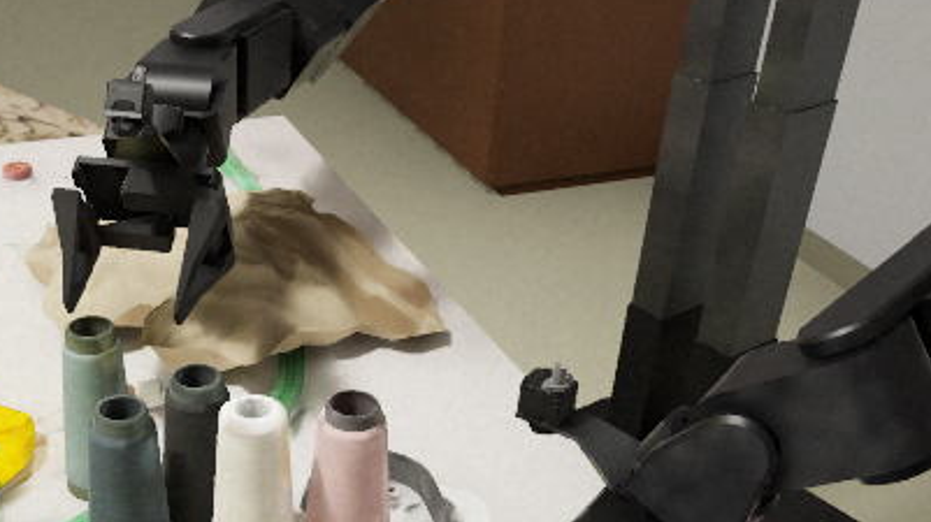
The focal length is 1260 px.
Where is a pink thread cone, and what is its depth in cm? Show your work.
Location: (356, 416)
Edge pixels: (308, 489), (390, 489)
Size in pixels = 390 - 308 = 82 px
Real size ≈ 4.8 cm
Depth = focal length × real size / size in pixels = 1260 × 4.8 / 82 = 73.8 cm
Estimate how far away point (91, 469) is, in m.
0.72
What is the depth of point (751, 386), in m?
0.59
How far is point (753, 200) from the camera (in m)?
1.23
